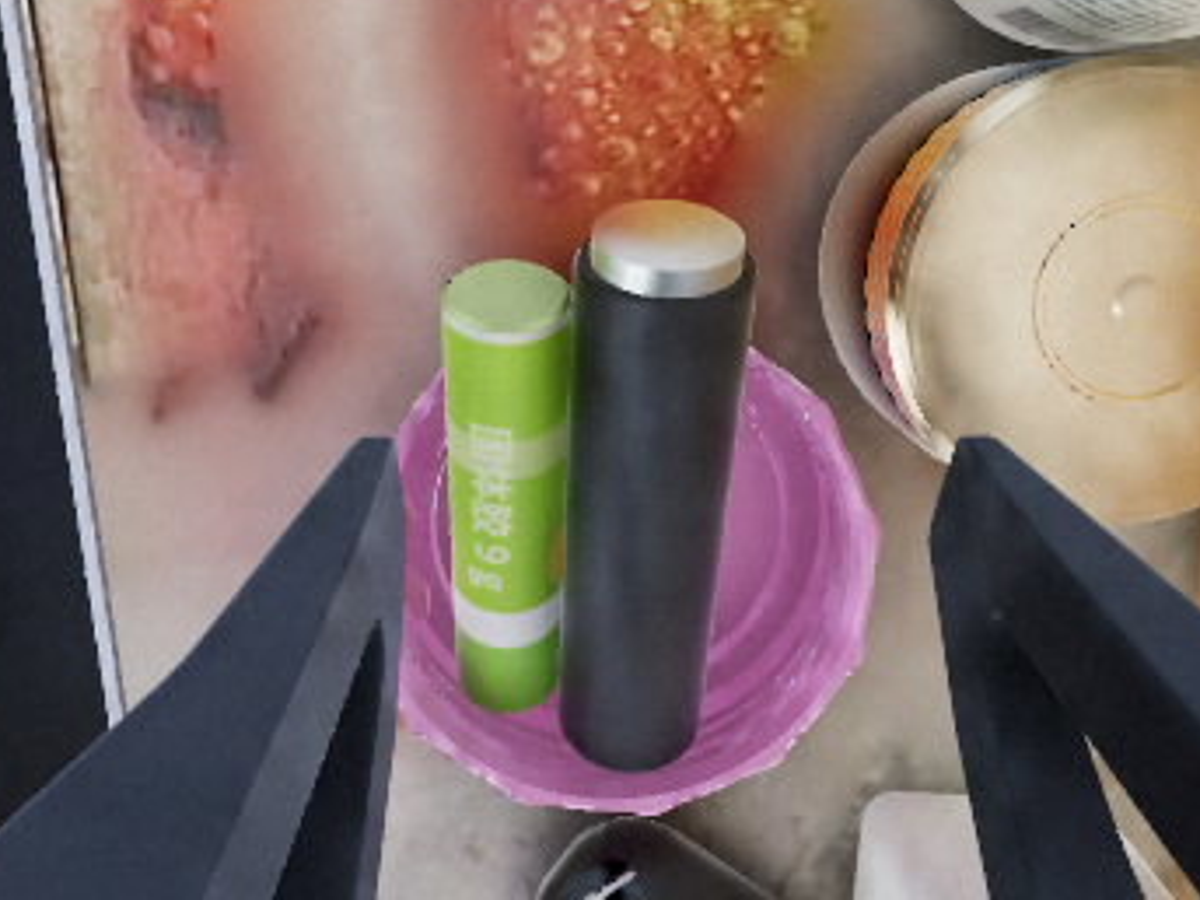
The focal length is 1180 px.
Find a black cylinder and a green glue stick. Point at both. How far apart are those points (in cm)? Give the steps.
Black cylinder: at (687, 358), depth ≈ 12.6 cm
Green glue stick: at (491, 379), depth ≈ 13.2 cm
Offset in the image plane ≈ 2.1 cm
Depth offset = 13.2 − 12.6 = 0.6 cm
Distance = √(offset in the image plane² + depth offset²) = √(2.1² + 0.6²) = 2.2 cm
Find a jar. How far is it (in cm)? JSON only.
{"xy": [876, 187], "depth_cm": 14.6}
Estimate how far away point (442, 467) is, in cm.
17.1
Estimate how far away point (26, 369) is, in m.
0.470
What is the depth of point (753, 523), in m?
0.175
